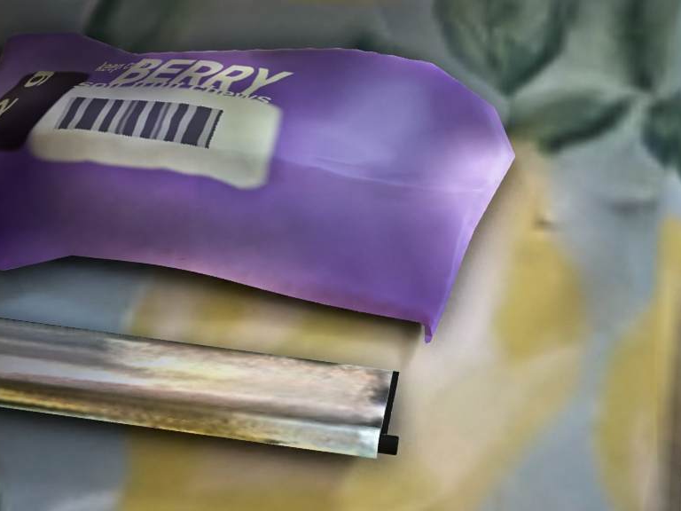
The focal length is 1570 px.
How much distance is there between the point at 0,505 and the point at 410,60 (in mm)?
104

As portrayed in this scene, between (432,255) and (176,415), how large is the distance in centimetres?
5.1

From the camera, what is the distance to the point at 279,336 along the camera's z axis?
262 mm

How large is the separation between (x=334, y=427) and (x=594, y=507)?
4.3 centimetres

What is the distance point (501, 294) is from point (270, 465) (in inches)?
1.93

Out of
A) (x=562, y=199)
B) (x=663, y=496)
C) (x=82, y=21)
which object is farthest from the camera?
(x=82, y=21)

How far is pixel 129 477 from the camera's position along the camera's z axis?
0.821 ft

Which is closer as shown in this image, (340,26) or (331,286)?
(331,286)

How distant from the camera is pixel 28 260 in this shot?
0.859ft

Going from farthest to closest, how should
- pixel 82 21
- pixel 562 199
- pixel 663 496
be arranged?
1. pixel 82 21
2. pixel 562 199
3. pixel 663 496

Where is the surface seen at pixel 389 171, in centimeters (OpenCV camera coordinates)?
(0.8, -1.4, 26.6)

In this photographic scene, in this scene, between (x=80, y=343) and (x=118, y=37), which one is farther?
(x=118, y=37)

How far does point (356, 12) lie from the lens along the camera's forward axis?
295mm

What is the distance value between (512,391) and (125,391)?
63 mm

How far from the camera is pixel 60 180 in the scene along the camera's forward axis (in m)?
0.260

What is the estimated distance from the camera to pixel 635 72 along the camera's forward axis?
288 mm

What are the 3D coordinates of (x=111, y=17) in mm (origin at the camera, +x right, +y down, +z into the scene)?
(-43, -45, 296)

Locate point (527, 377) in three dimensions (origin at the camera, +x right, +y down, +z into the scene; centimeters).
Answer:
(3.1, 2.0, 25.7)

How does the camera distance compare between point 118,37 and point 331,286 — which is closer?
point 331,286

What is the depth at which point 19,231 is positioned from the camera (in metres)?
0.261

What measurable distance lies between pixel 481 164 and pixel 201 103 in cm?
4.9

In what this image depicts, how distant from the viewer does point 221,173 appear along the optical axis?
25.8cm

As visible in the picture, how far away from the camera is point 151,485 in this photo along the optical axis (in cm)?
25.0
